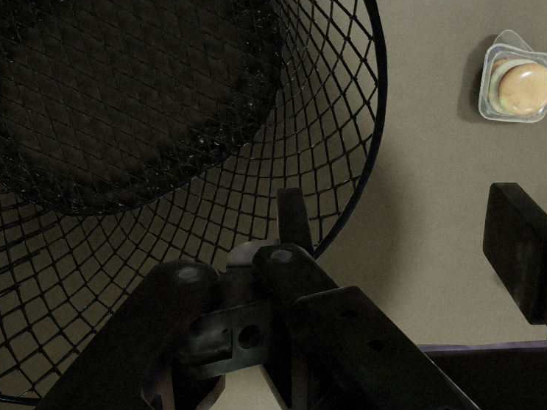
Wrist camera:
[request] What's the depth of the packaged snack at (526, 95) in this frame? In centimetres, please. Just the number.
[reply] 27.4
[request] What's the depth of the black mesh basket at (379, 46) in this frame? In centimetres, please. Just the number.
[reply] 18.2
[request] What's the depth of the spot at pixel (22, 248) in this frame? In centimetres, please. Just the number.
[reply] 31.9
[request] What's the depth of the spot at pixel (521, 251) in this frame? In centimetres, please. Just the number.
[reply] 14.7
